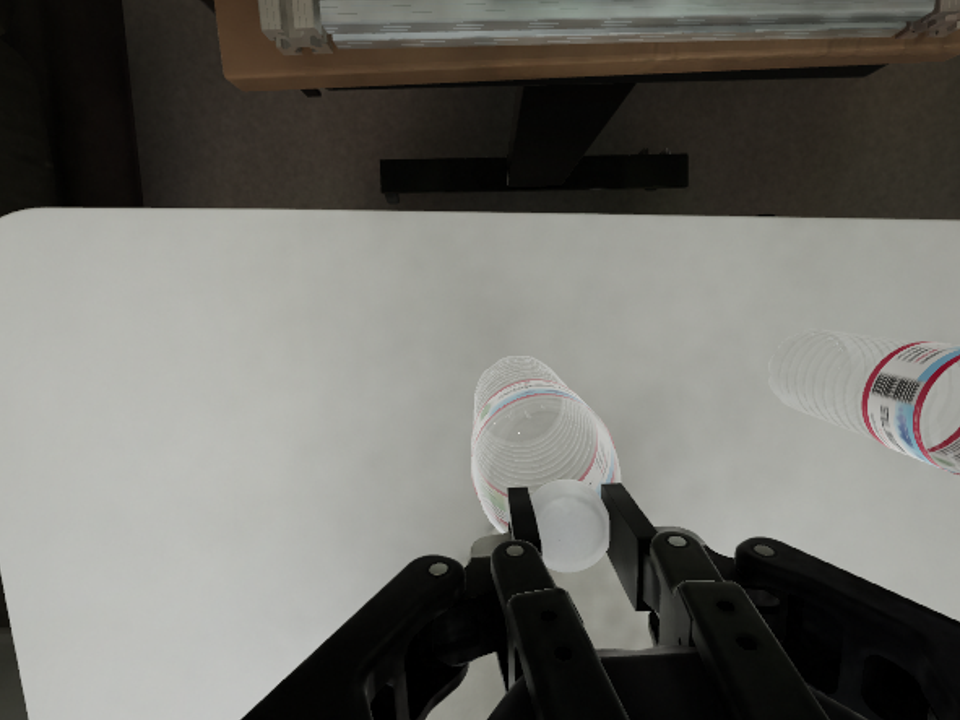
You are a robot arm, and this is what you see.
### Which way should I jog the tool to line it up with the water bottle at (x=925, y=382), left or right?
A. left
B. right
B

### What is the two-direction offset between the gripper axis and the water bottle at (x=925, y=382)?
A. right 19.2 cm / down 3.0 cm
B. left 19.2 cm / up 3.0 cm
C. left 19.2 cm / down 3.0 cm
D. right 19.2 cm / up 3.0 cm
D

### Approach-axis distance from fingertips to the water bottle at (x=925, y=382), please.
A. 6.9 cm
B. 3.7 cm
A

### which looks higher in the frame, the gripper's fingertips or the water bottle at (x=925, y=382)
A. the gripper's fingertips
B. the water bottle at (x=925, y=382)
B

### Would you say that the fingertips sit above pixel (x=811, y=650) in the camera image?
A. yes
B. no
A

